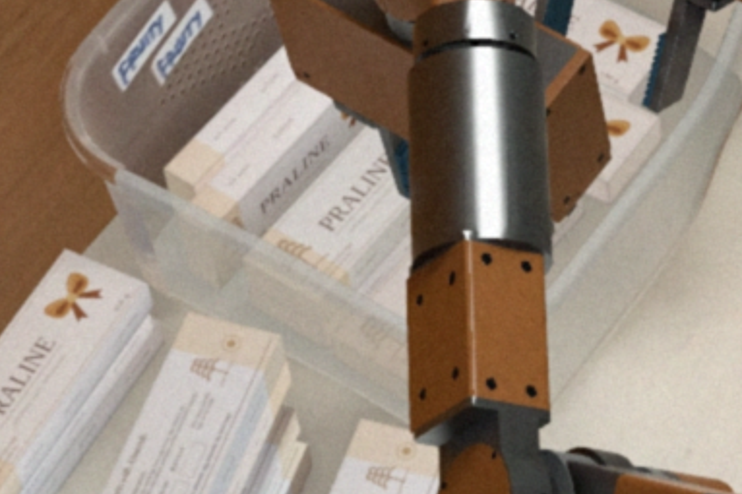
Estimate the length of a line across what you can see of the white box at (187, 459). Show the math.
True span ~ 5.6 cm
Opposite edges: (129, 433), (232, 480)
Span in pixels = sqrt((232 - 129)**2 + (480 - 433)**2) = 113 px
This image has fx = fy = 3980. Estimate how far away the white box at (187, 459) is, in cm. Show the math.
Depth = focal length * true span / span in pixels = 3980 * 5.6 / 113 = 197.2 cm
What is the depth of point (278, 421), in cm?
204.2
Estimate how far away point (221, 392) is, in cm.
200.4
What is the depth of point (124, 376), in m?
2.100
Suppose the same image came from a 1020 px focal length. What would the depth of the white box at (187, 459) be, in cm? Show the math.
Depth = focal length * true span / span in pixels = 1020 * 5.6 / 113 = 50.5 cm
